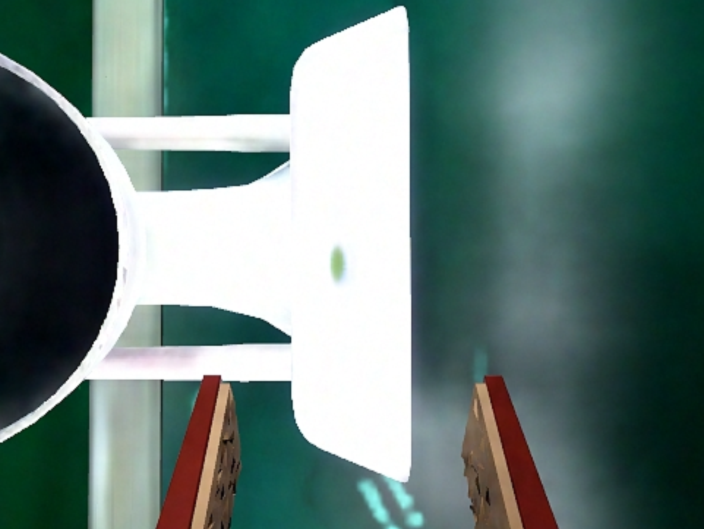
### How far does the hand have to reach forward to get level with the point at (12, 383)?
0.006 meters

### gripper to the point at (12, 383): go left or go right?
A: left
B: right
A

